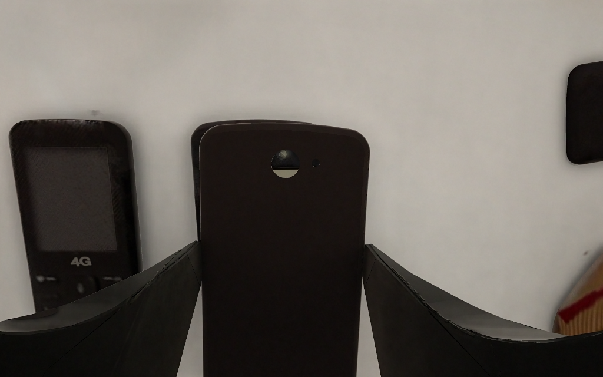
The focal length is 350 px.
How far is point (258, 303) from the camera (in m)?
0.147
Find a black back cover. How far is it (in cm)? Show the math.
Location: (309, 307)
Edges: (201, 249), (364, 249)
Apparent size = 364 − 201 = 163 px
Physical size ≈ 6.7 cm
Depth = focal length × physical size / apparent size = 350 × 6.7 / 163 = 14.4 cm
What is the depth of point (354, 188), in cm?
14.1
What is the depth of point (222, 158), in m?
0.138
